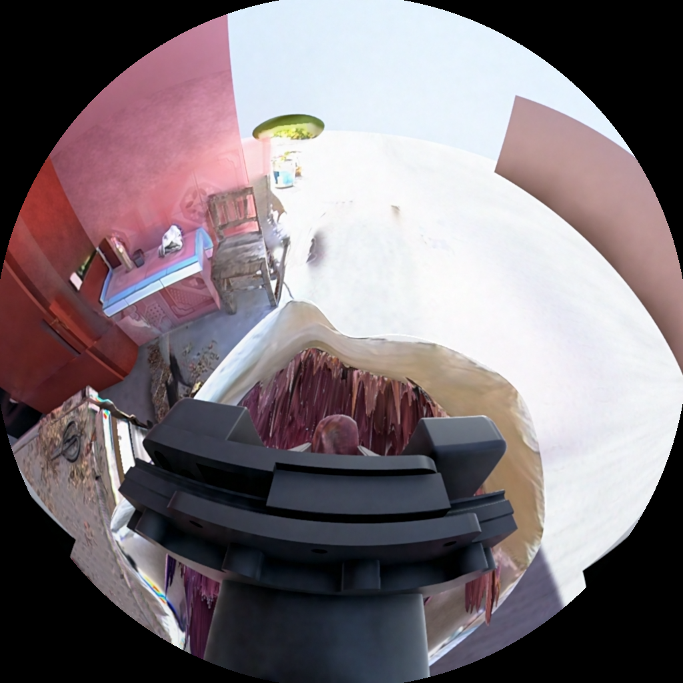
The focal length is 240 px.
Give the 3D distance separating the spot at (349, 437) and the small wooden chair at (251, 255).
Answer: around 1.149 m
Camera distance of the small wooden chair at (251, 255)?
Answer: around 1.082 m
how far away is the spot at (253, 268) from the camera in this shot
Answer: around 1.029 m
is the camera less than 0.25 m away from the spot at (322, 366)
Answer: no
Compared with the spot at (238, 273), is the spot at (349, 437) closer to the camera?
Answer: yes
